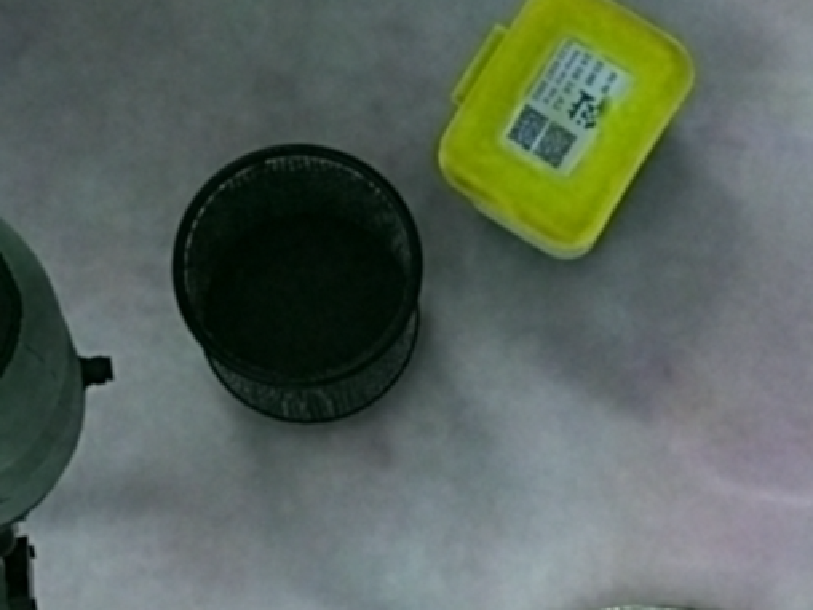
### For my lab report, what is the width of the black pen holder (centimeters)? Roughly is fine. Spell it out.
nine centimetres

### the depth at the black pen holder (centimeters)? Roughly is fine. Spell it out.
one hundred ninety-five centimetres

